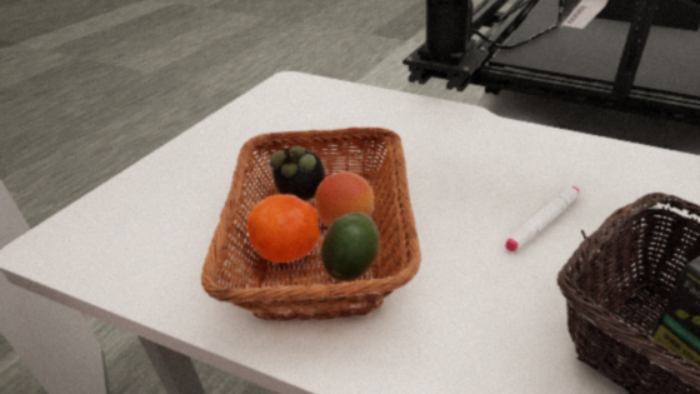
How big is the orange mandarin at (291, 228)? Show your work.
Real size ≈ 7.1 cm
Edge pixels: (247, 228), (318, 228)
Size in the image = 318 − 247 = 71 px
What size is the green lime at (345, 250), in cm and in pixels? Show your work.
Real size ≈ 6.7 cm
Edge pixels: (326, 271), (374, 222)
Size in the image = √((374 − 326)² + (271 − 222)²) = 69 px
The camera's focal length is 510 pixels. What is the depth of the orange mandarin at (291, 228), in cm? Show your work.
Distance = focal length × real size ÷ size in the image = 510 × 7.1 ÷ 71 = 51.0 cm
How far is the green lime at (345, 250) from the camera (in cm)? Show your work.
Distance = focal length × real size ÷ size in the image = 510 × 6.7 ÷ 69 = 49.5 cm
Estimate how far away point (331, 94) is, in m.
0.904
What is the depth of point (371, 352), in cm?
47.6
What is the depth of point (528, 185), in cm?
68.8
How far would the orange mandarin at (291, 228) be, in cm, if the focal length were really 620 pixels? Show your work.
Distance = focal length × real size ÷ size in the image = 620 × 7.1 ÷ 71 = 62.0 cm
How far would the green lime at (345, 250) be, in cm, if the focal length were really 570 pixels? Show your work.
Distance = focal length × real size ÷ size in the image = 570 × 6.7 ÷ 69 = 55.3 cm
